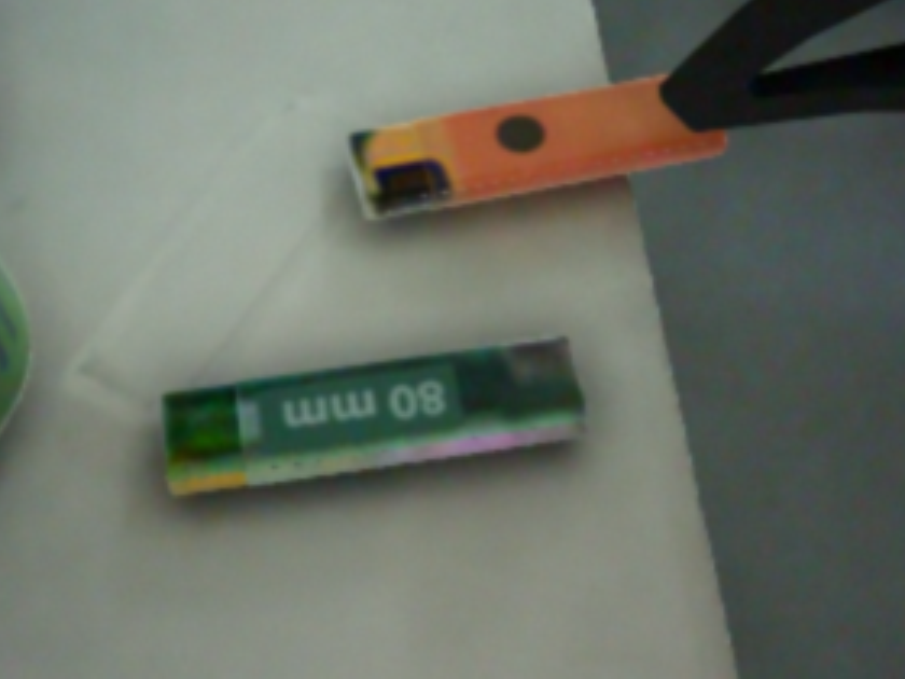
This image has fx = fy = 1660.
Operator: To pick up the small dark green block at <473, 412>, how wide is it across?
Robot: 0.021m
Operator: Need the small dark green block at <473, 412>'s length.
[A] 0.079m [B] 0.133m
Robot: [A]
